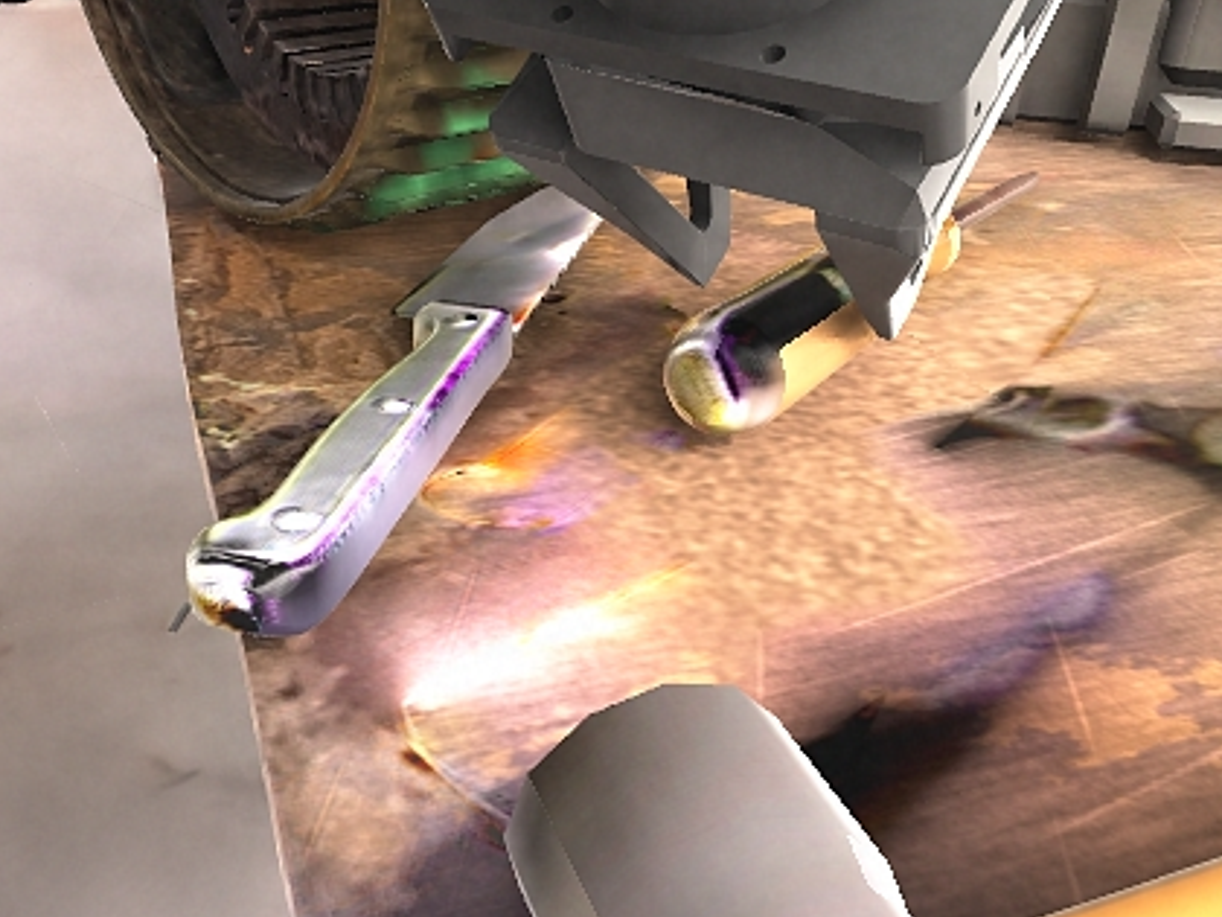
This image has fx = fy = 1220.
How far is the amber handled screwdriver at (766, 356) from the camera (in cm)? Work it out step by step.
Actual size ≈ 2.8 cm
Edge pixels: (730, 294), (794, 403)
Size in the image = √((794 - 730)² + (403 - 294)²) = 126 px
Depth = focal length × actual size / size in the image = 1220 × 2.8 / 126 = 27.1 cm
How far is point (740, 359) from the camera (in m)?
0.246
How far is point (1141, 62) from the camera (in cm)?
47.5
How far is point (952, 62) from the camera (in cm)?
18.1
